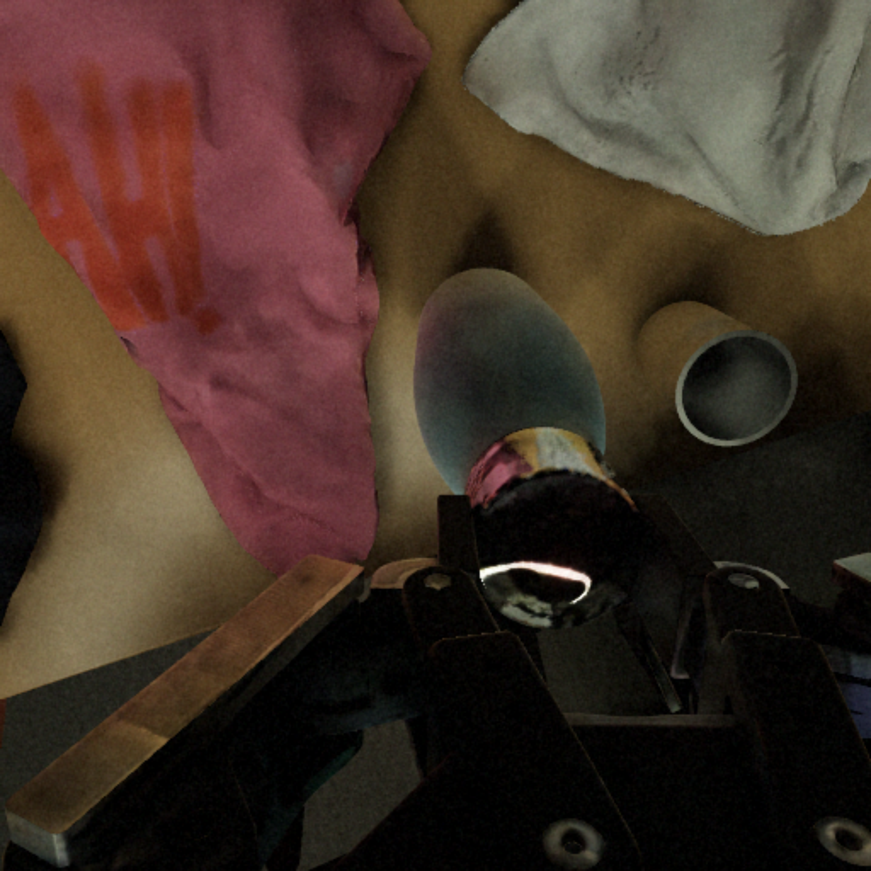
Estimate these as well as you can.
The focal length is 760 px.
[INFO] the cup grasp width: 0.061 m
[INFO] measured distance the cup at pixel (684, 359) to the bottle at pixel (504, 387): 0.182 m
